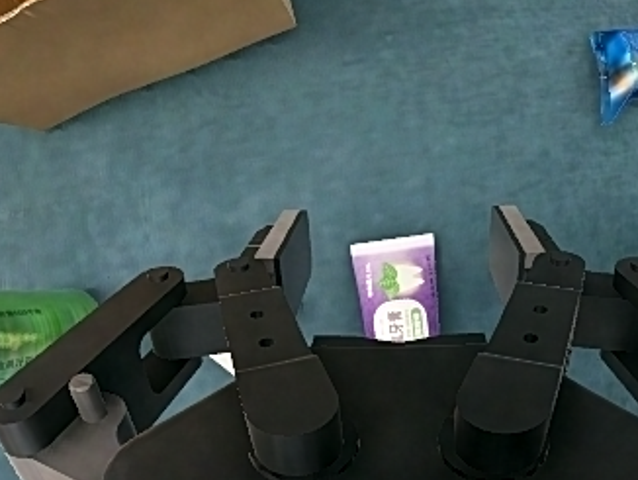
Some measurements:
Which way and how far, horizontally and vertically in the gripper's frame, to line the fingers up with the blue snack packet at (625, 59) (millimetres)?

Shift 147 millimetres right and 50 millimetres up.

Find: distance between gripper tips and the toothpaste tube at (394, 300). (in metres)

My estimate: 0.152 metres.

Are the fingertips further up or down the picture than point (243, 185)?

The fingertips are further down in the picture.

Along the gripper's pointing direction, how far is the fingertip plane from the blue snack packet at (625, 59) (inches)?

Around 6.6 inches to go.

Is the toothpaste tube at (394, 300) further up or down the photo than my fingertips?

The toothpaste tube at (394, 300) is further down in the photo.

